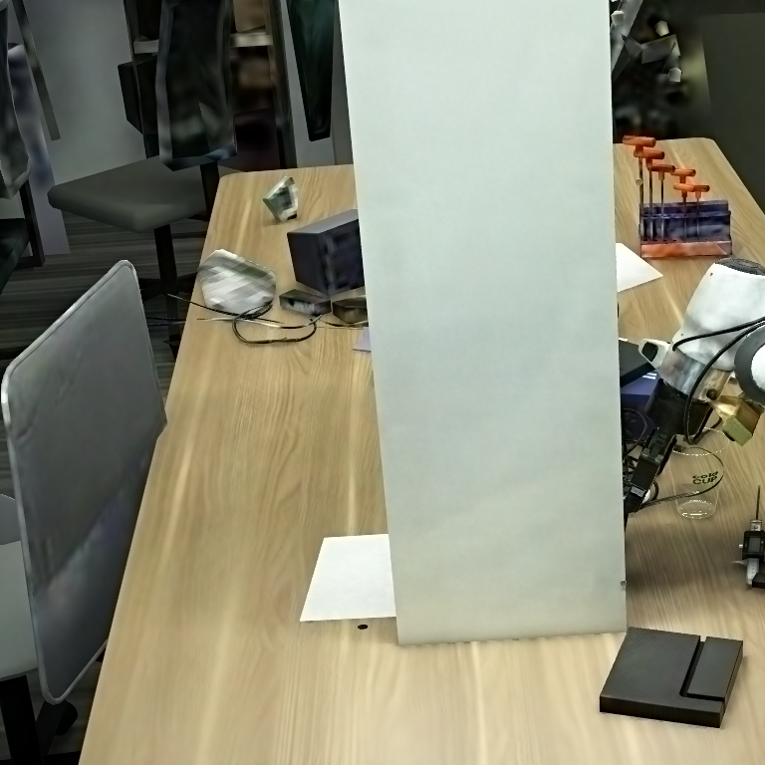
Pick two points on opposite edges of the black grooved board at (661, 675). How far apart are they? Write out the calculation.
Actual size ~ 15.0 cm
Edge pixels: (611, 668), (733, 685)
Apparent size = sqrt((733 - 611)**2 + (685 - 668)**2) = 123 px
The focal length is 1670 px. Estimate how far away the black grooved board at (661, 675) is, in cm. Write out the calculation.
Distance = focal length * actual size / apparent size = 1670 * 15.0 / 123 = 203.7 cm
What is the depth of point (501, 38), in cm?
185.8
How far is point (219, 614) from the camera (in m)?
2.27
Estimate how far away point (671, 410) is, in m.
2.13
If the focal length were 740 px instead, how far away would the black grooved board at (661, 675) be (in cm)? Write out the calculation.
Distance = focal length * actual size / apparent size = 740 * 15.0 / 123 = 90.2 cm
